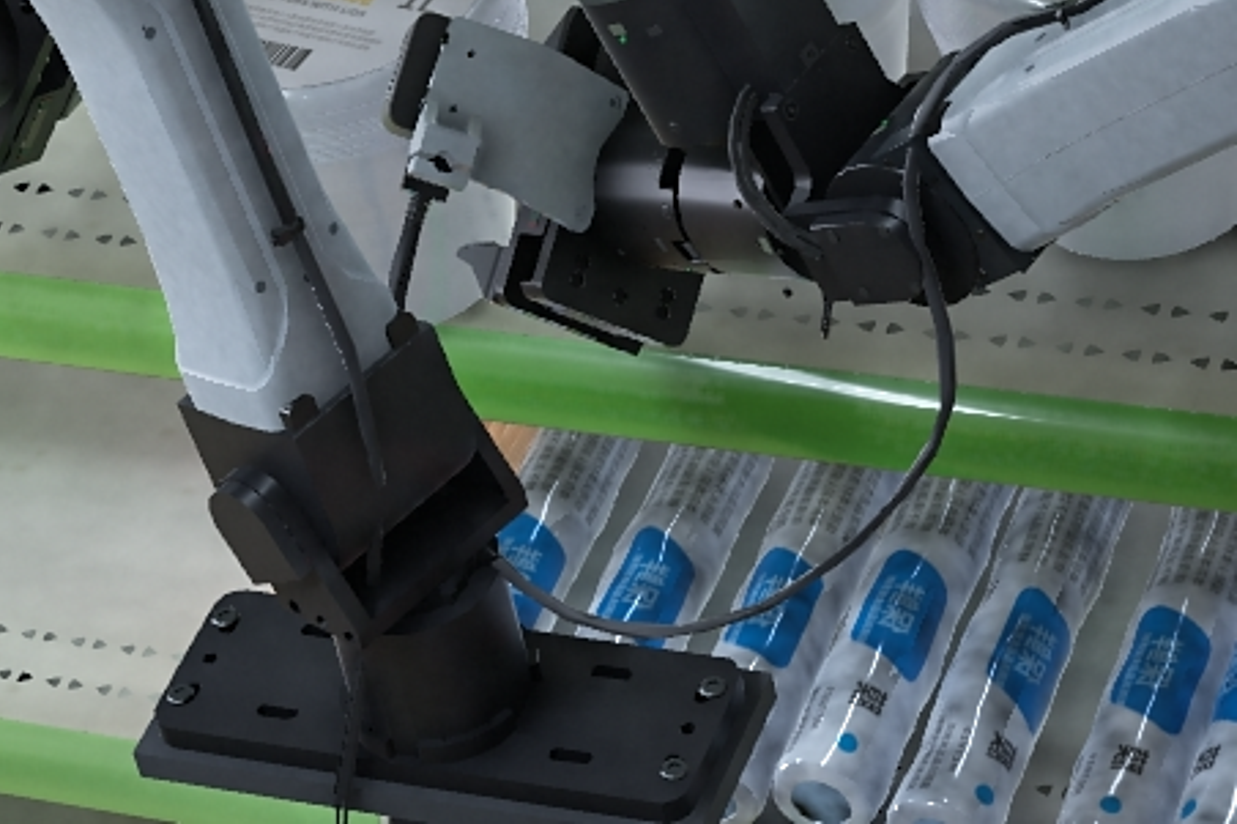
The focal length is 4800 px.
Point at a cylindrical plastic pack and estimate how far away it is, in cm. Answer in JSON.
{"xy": [1033, 644], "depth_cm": 195.1}
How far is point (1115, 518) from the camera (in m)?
2.016
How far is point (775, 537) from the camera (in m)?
2.030
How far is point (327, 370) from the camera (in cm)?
155.4
